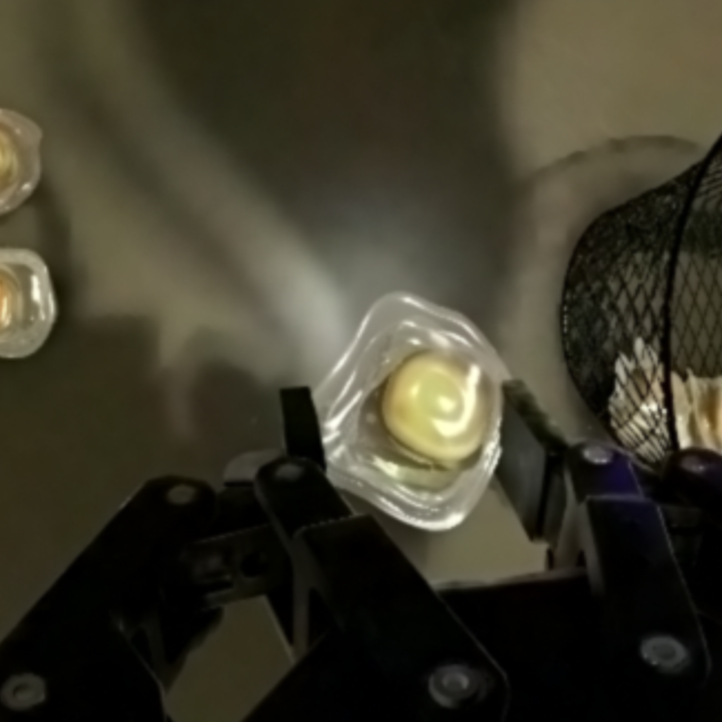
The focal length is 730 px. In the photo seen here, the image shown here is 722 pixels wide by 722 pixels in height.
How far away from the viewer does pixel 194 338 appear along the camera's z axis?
28.0 centimetres

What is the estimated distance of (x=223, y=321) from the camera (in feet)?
0.927

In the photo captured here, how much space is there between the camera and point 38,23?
258mm

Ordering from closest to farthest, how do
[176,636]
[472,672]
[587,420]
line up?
1. [472,672]
2. [176,636]
3. [587,420]

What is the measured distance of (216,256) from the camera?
0.921 ft

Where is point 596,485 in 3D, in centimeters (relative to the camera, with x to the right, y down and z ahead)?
(4.1, 2.1, 12.2)

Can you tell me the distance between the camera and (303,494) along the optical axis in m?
0.118

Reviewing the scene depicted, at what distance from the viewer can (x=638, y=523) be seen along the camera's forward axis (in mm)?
103

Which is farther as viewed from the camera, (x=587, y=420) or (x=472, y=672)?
(x=587, y=420)

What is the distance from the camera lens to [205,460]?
11.15 inches

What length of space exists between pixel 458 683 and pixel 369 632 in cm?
1.3

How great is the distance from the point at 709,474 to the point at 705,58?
29.7cm

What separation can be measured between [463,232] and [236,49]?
12.1 centimetres

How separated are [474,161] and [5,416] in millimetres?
221

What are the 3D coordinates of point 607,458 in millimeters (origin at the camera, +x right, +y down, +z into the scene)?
(46, 18, 131)

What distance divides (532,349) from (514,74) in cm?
12.3

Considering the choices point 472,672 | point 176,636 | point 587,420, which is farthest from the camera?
point 587,420

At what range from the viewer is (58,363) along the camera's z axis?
0.878 feet

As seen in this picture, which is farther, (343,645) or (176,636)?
(176,636)

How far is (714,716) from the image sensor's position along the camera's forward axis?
0.245 feet

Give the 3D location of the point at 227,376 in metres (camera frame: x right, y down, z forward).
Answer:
(-0.052, 0.006, 0.284)
